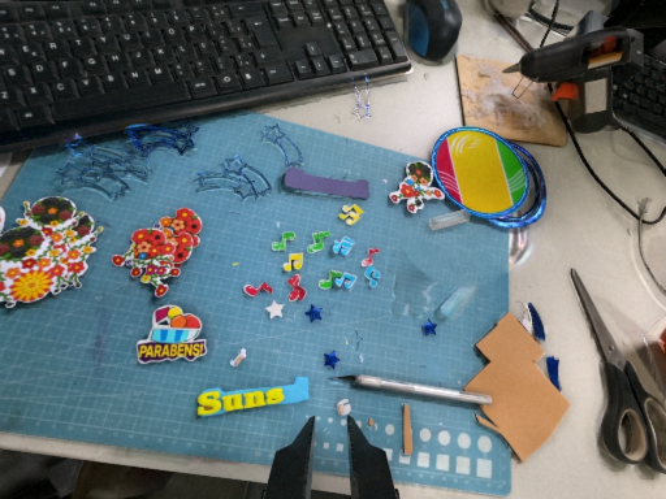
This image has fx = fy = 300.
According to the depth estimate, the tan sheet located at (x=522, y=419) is 26.1cm from the camera.
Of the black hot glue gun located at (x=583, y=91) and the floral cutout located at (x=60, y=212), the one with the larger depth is the black hot glue gun.
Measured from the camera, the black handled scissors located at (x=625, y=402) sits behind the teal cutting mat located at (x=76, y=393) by 6.6cm.
